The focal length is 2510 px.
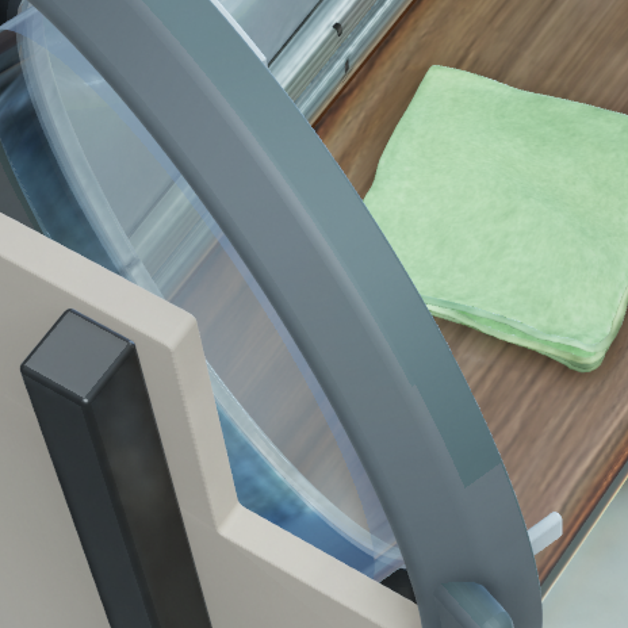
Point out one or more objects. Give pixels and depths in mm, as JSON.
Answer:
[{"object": "light green towel", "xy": [482, 215], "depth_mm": 897}]

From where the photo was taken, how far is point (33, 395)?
0.566 metres

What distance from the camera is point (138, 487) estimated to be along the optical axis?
59.6 cm

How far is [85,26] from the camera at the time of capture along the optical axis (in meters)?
0.538

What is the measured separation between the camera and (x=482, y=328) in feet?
2.872

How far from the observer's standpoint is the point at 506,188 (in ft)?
2.955

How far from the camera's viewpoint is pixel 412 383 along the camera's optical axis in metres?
0.526

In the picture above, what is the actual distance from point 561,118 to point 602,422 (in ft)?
0.403

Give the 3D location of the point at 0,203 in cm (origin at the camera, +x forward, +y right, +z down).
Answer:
(72.0, -9.0, -3.2)

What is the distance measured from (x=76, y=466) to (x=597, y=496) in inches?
11.79

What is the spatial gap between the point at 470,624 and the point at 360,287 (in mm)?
84

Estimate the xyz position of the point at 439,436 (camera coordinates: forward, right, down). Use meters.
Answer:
(0.531, 0.027, 0.026)

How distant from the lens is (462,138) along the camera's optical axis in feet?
2.999

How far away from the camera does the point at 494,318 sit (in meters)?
0.874

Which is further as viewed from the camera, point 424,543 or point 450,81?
point 450,81

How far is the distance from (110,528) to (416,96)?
14.29 inches
